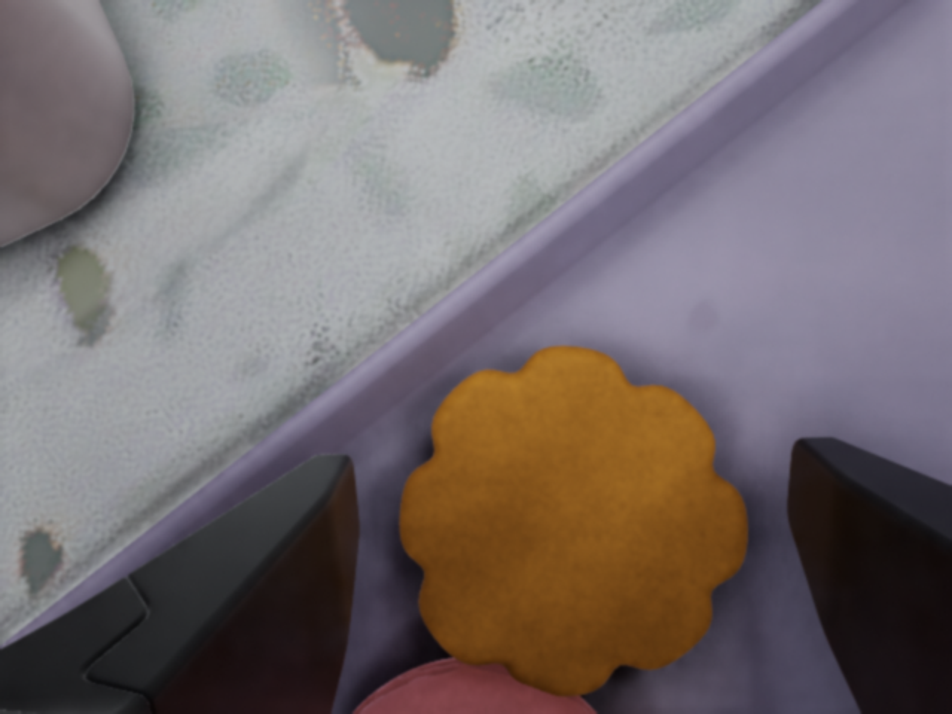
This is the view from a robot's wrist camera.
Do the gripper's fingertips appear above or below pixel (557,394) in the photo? below
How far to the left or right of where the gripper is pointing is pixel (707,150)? right 1.9 cm
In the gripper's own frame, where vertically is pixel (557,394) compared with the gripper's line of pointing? up 0.8 cm
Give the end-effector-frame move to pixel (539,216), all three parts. left 0.2 cm, up 2.3 cm and forward 3.6 cm
